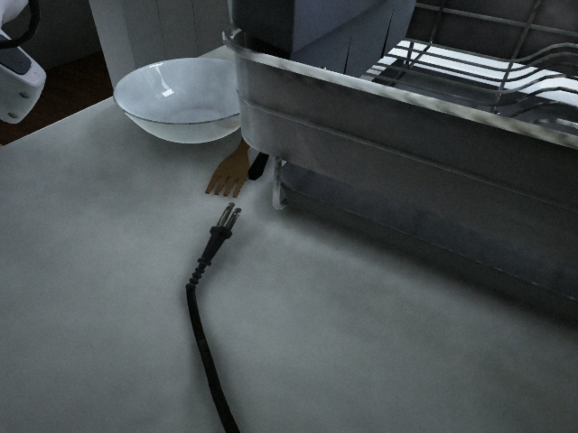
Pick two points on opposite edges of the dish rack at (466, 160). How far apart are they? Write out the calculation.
Physical size ≈ 18.4 cm
Edge pixels: (242, 134), (573, 134)
Apparent size = 573 - 242 = 331 px
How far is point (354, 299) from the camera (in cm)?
24.4
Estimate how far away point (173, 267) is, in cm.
25.7
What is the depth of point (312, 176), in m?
0.319
